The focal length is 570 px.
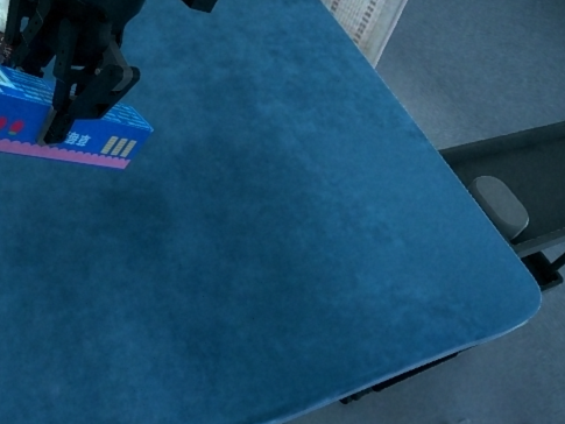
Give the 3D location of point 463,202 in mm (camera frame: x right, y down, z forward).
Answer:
(235, -13, 760)

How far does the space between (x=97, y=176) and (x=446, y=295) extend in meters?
0.42

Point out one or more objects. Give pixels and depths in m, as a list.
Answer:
- grey rounded block [505, 210]: 0.844 m

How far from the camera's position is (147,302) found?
0.55m

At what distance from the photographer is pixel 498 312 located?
0.66 meters

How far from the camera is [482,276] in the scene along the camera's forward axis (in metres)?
0.69

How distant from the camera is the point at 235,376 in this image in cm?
53.1

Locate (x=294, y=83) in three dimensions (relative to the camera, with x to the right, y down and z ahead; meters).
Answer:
(0.016, -0.185, 0.817)

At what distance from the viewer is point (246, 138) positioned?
2.375 feet

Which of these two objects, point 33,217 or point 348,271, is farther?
point 348,271

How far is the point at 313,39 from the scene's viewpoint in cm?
89.7

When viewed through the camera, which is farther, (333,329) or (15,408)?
(333,329)

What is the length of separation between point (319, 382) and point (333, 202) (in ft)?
0.76

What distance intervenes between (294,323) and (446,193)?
303mm

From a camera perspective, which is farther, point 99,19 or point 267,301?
point 267,301

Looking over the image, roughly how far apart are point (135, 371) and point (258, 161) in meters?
0.30

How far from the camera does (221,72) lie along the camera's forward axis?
2.587 feet

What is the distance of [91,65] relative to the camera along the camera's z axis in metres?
0.43
